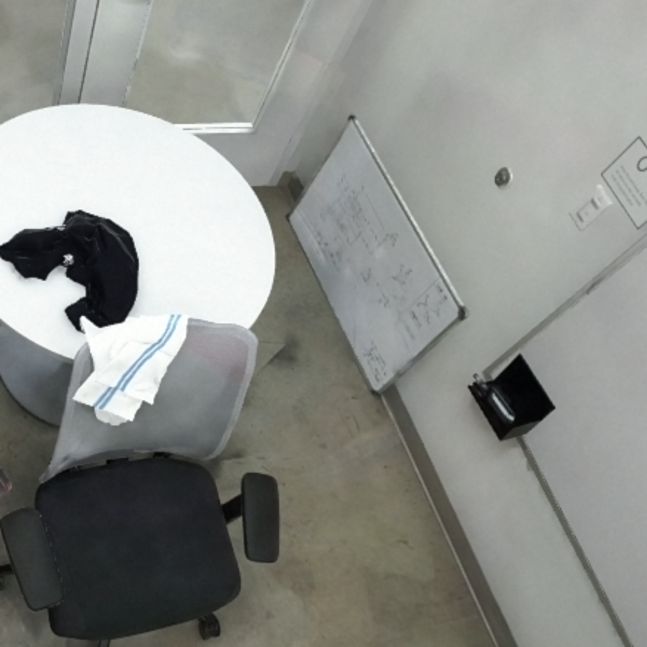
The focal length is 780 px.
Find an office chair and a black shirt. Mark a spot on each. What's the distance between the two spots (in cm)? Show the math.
Office chair: at (175, 544), depth ≈ 205.7 cm
Black shirt: at (105, 247), depth ≈ 198.9 cm
Offset across the image ≈ 79.2 cm
Depth offset = 205.7 - 198.9 = 6.8 cm
Distance = √(offset across the image² + depth offset²) = √(79.2² + 6.8²) = 79.5 cm
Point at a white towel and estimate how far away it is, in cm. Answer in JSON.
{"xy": [149, 343], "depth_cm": 166.1}
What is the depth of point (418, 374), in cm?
280.3
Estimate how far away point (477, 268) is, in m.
2.463
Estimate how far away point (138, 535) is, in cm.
204.0
